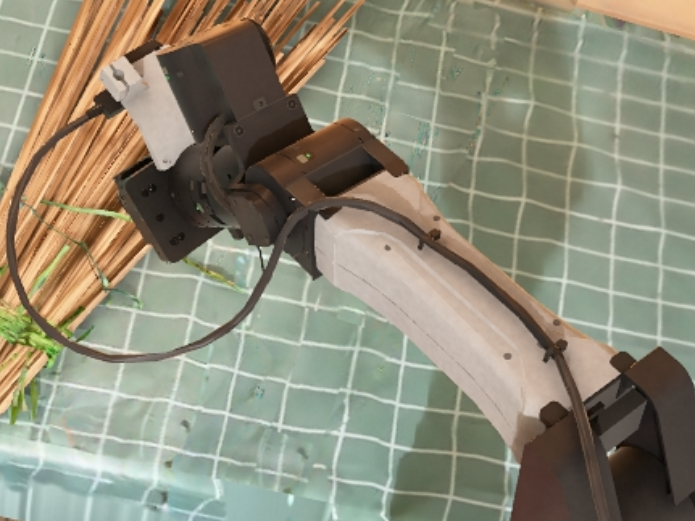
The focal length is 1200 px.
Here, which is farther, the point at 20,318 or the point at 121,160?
the point at 121,160

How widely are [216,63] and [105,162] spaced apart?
411 millimetres

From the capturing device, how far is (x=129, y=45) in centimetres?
114.4

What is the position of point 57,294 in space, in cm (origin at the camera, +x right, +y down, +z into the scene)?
(-24.2, 2.8, 101.3)

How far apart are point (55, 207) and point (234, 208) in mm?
406

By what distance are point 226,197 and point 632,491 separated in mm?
283

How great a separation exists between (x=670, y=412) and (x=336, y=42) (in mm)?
713

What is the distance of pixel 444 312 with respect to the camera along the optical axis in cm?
60.2

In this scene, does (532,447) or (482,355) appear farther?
(482,355)

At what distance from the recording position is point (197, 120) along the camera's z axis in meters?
0.725

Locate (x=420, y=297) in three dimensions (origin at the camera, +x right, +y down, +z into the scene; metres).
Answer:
(0.037, 0.019, 0.611)

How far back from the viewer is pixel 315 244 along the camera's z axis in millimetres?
662

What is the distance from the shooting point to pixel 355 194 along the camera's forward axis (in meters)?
0.651

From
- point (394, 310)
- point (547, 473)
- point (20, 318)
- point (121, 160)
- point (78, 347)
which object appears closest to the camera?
point (547, 473)

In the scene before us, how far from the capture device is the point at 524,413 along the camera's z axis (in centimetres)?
56.3

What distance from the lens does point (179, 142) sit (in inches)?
31.71

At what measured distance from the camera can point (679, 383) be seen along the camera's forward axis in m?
0.566

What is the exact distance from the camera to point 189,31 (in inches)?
46.92

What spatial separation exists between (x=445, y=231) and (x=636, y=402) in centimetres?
13.4

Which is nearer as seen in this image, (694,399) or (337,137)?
(694,399)

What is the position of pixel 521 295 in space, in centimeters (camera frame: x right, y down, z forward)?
(8.9, 1.8, 60.6)

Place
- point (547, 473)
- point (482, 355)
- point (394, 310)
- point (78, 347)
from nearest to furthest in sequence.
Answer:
point (547, 473)
point (482, 355)
point (394, 310)
point (78, 347)

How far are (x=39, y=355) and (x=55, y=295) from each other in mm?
56
